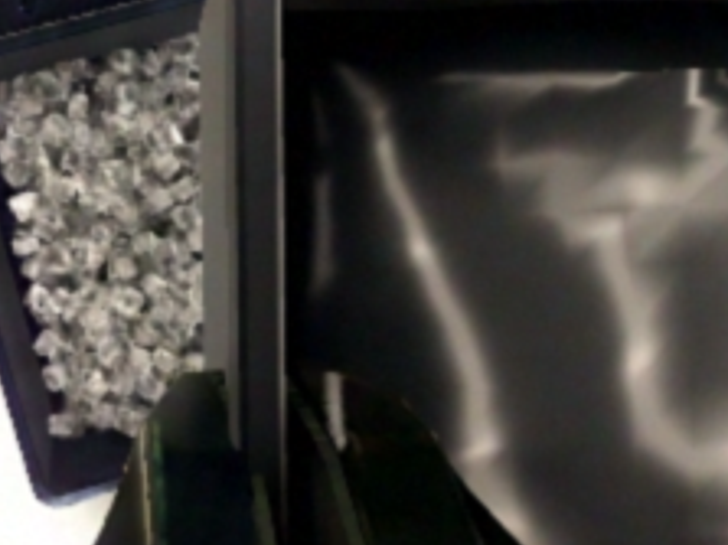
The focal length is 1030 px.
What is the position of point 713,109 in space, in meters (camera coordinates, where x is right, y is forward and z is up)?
(0.039, 0.129, 0.019)

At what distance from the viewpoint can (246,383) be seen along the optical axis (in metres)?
0.075

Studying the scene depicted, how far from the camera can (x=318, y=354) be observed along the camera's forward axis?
123mm

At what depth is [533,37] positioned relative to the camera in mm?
130

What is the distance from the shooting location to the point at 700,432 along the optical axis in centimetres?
12.8

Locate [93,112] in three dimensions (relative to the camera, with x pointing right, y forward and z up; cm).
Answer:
(-7.7, 28.4, 4.6)

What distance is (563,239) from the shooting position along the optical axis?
123mm

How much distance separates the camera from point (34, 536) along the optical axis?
31.2 centimetres

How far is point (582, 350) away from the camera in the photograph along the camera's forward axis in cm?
12.3

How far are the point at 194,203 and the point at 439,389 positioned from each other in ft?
0.585

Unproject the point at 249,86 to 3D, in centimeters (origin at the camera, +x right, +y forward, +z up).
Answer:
(-0.8, 7.4, 1.3)

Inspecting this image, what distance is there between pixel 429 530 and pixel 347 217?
2.27 inches

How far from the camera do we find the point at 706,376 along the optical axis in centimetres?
12.8

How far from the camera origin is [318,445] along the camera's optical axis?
0.079 meters
